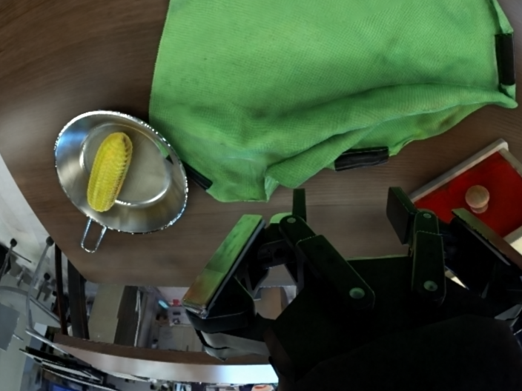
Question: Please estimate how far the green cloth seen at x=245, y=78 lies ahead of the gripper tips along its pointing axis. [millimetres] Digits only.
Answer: 41

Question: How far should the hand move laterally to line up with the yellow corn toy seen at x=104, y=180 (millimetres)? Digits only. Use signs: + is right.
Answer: -190

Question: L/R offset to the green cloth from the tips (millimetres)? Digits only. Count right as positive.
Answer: -69

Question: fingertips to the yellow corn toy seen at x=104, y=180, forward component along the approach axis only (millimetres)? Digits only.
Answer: 12

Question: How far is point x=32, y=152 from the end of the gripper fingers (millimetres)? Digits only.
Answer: 311

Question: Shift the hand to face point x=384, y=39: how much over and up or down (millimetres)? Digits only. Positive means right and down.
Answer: [30, -109]

